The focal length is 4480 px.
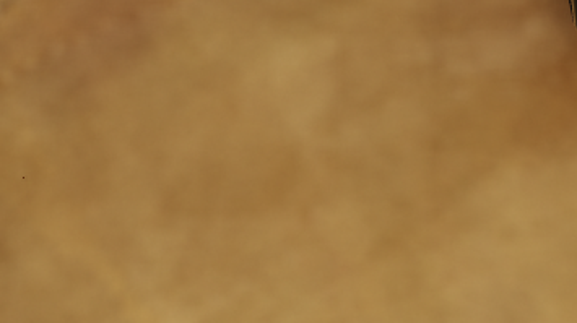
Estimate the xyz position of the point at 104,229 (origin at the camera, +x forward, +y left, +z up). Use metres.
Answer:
(0.496, 0.020, -0.008)

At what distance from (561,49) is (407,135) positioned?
2.0 cm

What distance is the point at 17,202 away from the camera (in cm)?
48.6

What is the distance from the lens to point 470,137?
1.659ft

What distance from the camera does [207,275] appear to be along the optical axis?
1.664 ft

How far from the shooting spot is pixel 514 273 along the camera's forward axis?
1.702 ft

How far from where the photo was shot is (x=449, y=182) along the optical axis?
1.672 feet

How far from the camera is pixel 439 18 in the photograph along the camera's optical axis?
1.614 feet

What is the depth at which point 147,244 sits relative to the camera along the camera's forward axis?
19.71 inches

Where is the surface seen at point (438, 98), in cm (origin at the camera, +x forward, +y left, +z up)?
(50.1, -1.7, 0.7)

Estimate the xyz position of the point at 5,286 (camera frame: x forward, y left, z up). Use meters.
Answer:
(0.493, 0.031, -0.014)

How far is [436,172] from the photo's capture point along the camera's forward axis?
1.668 ft

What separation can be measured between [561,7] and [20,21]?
64mm

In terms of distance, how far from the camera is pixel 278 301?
0.51 meters
